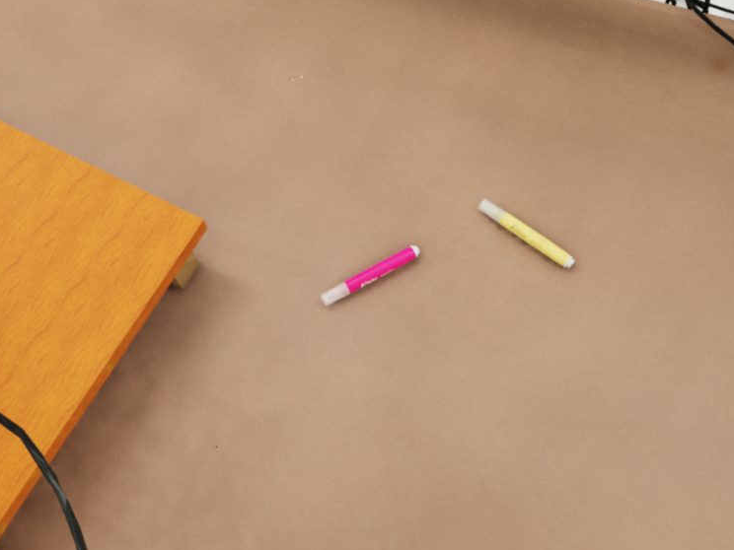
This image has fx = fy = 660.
**Tell me how far into the scene the yellow pen at (517, 226) sits, measured from the camera. I need it in centimetres. Tell me briefly.**
Somewhere near 83.0 centimetres.

**Camera-to-pink pen at (385, 268) range (centimetres)? Answer in a sentence.**
Its depth is about 80.7 centimetres.

**Give me the direct distance from the spot at pixel (40, 224) to the yellow pen at (517, 226). I need it in centimetres. Tell me briefly.**
About 56.5 centimetres apart.

**Determine whether the spot at pixel (40, 224) is positioned at a distance of less than 30 centimetres from the camera. (Y/N)**
N

**Range to the spot at pixel (251, 489) (centimetres)? Answer in a sentence.**
That's 71.7 centimetres.

**Which is further into the scene, the spot at pixel (268, 115) or the spot at pixel (345, 470)? Answer in a sentence.**
That would be the spot at pixel (268, 115).

